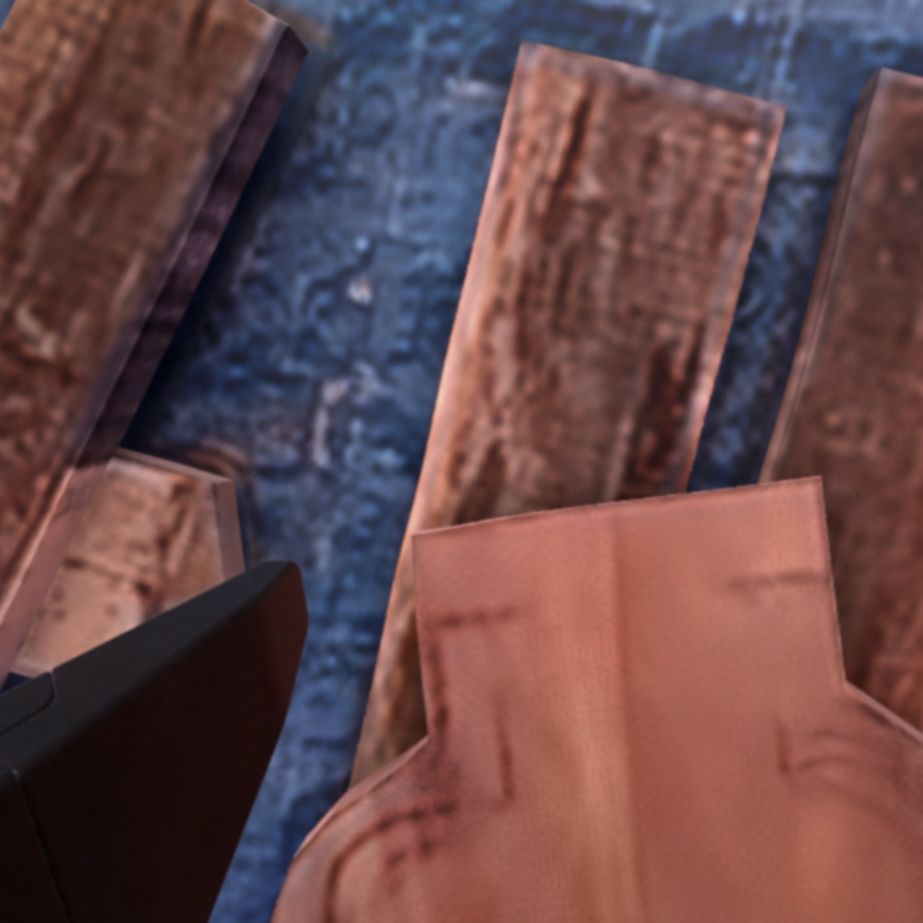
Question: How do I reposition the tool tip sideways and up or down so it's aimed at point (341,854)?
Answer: 5.0 centimeters to the left, 6.8 centimeters down

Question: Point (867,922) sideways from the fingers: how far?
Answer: 4.8 centimeters to the right

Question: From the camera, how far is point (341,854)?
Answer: 15.5 centimeters

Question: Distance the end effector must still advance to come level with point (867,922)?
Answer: 1.1 centimeters

